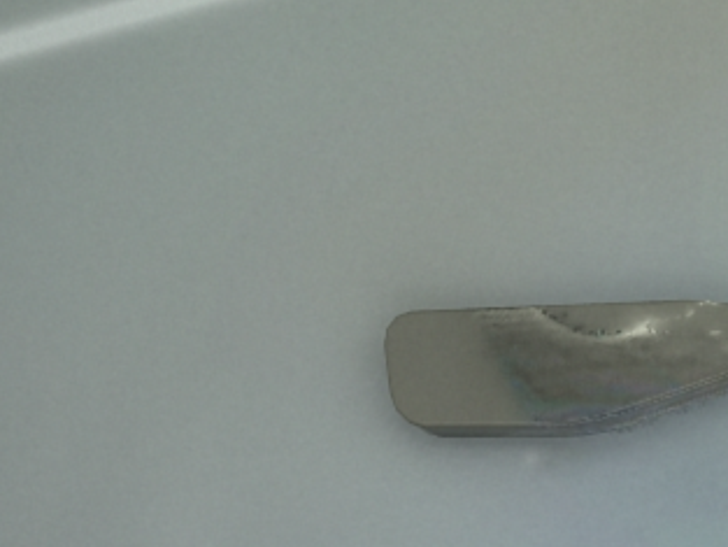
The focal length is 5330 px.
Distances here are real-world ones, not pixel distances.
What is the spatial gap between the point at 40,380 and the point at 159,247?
0.051m

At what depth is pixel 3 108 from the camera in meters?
1.544

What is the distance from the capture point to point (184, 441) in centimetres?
148.5

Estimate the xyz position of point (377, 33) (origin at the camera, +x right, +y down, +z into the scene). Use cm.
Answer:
(0.4, -6.7, 149.5)

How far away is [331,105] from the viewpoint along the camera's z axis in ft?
4.904

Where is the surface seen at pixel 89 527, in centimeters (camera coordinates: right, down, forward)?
(-7.7, 7.1, 149.1)

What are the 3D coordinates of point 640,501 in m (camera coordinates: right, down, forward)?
(0.074, 0.061, 1.417)

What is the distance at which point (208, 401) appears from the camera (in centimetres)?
148.5

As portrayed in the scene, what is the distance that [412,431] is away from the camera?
145.4 centimetres

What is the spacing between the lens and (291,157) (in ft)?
4.907

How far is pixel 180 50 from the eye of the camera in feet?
4.995

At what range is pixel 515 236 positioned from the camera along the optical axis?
1457 mm

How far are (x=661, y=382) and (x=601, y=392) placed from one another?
18mm

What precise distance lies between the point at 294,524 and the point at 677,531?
115 millimetres

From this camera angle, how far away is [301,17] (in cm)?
150.8
